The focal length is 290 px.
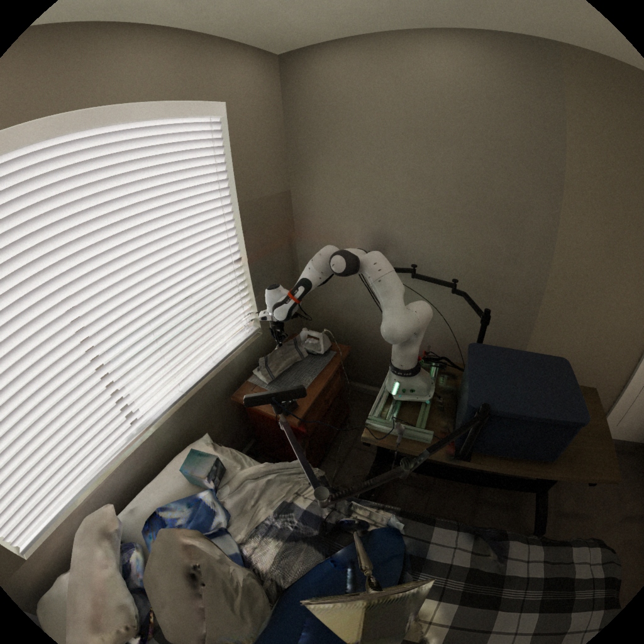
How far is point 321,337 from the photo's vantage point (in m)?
1.645

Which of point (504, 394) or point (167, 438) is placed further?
point (167, 438)

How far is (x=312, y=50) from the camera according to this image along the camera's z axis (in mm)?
1115

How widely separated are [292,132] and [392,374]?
58.12 inches

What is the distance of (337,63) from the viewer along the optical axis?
111.7 cm

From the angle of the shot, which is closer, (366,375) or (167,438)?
(167,438)

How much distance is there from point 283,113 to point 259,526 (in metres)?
2.067

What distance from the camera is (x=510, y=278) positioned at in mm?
1318

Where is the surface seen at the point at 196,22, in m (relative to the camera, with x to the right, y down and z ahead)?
(-0.530, -1.266, 0.643)

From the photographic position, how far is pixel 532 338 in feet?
4.572

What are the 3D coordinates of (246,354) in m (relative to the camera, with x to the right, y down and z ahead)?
(-0.444, 0.190, 1.634)

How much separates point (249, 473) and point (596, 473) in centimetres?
143.9

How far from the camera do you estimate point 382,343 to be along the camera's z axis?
77.03 inches

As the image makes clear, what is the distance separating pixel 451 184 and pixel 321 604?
5.478 ft

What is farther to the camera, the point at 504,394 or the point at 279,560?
the point at 504,394

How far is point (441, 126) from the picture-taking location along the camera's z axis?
1104 mm

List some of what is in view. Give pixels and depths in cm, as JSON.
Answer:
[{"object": "beige pillow", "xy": [198, 571], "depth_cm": 48.9}, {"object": "white bed sheet", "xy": [244, 509], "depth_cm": 86.9}, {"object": "white striped cloth towel", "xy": [281, 363], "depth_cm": 158.3}, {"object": "table lamp", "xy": [400, 602], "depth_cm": 38.5}, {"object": "storage tub", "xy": [520, 383], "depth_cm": 85.0}]

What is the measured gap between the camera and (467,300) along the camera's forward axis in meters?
1.333
